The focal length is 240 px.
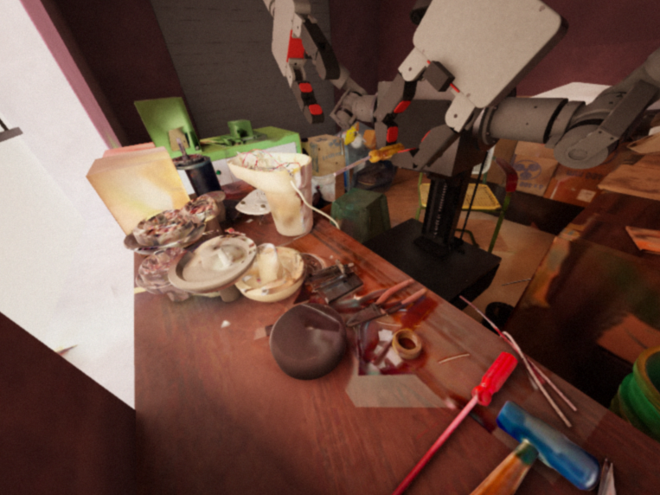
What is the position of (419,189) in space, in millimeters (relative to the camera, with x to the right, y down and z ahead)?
(613, -399, 1621)

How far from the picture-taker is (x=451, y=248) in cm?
115.6

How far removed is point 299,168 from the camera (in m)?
0.639

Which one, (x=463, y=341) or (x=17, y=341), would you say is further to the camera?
(x=463, y=341)

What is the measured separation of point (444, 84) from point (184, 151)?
100.1 centimetres

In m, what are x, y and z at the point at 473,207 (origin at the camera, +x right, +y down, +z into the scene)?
(0.811, -0.228, 1.345)

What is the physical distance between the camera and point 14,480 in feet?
0.625

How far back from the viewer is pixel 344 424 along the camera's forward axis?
353 millimetres

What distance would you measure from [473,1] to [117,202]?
0.869 meters

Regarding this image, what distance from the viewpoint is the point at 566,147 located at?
492mm

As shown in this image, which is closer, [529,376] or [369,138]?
[529,376]

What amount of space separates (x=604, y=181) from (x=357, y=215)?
1121 mm

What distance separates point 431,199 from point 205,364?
1.053 meters

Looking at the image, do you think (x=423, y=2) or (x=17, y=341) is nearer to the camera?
(x=17, y=341)

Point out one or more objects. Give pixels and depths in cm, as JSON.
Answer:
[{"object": "pale yellow carton", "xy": [144, 180], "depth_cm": 66.0}, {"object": "cream appliance housing", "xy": [277, 180], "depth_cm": 63.6}, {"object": "yellow screwdriver", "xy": [380, 155], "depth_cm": 49.1}, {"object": "red screwdriver", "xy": [509, 363], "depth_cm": 37.6}]

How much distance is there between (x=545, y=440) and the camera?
0.952 ft

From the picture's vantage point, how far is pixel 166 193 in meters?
0.704

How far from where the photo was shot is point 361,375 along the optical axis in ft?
1.340
